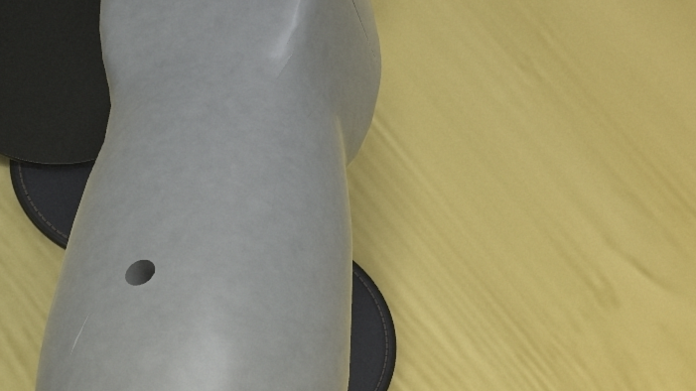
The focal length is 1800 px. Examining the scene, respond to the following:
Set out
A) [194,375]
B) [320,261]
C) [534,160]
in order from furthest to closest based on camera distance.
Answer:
[534,160] > [320,261] > [194,375]

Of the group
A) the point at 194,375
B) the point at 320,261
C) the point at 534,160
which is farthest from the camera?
the point at 534,160

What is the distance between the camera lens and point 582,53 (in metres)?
0.919

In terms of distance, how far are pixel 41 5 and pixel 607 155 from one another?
11.36 inches

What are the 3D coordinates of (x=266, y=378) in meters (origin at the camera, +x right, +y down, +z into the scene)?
(-0.026, 0.058, 0.567)

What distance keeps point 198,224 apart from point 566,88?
14.11 inches

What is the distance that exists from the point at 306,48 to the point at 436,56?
0.842 ft

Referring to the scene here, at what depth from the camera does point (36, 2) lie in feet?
2.895

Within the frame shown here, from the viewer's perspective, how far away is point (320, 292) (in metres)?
0.601

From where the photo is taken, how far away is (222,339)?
0.566 metres

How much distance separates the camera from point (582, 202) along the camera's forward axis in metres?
0.873

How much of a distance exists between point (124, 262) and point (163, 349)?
3.9 centimetres

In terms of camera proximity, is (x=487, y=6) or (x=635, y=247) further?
(x=487, y=6)

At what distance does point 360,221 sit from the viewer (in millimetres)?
853

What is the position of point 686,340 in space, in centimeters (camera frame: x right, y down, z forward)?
(15.9, 6.8, 84.1)

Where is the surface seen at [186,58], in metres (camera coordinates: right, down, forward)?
(-0.059, -0.050, 0.656)

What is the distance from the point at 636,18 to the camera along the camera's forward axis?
935 mm

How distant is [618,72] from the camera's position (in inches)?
36.03

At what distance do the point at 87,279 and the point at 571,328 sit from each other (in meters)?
0.312

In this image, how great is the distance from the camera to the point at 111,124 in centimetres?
65.7

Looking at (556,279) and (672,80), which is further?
(672,80)

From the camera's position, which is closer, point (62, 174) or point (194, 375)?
point (194, 375)

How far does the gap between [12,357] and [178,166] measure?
0.729 ft
